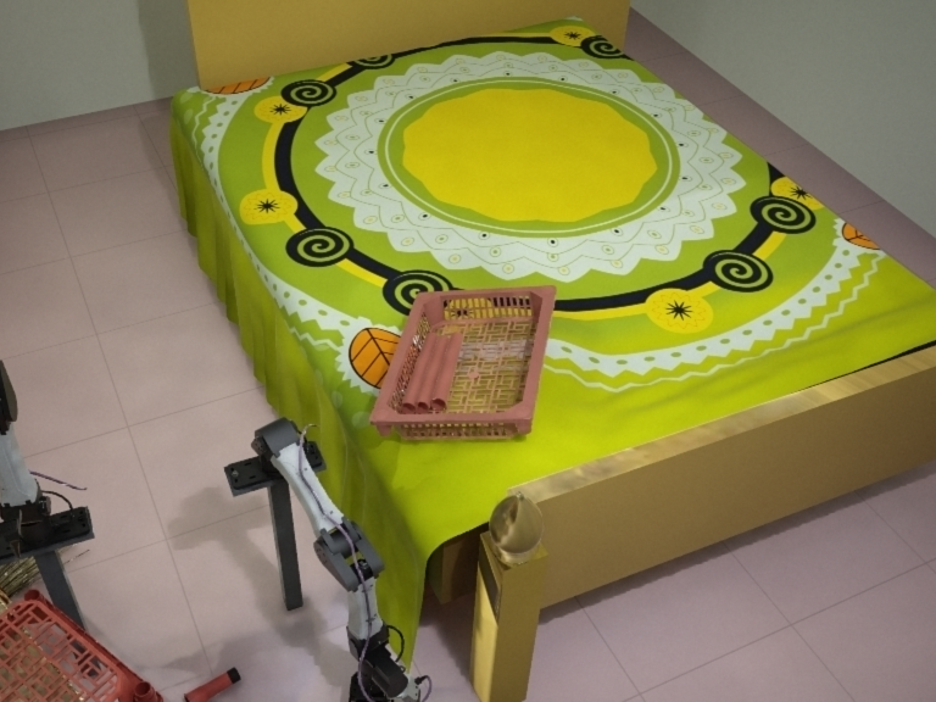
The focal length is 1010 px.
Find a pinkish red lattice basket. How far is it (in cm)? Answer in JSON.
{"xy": [544, 308], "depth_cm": 241.3}
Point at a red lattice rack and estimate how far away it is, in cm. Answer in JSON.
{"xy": [133, 686], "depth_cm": 181.8}
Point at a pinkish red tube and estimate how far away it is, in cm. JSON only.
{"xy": [428, 394], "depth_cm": 229.7}
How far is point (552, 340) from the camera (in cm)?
245.7
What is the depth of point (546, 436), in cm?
218.3
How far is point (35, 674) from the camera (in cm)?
183.9
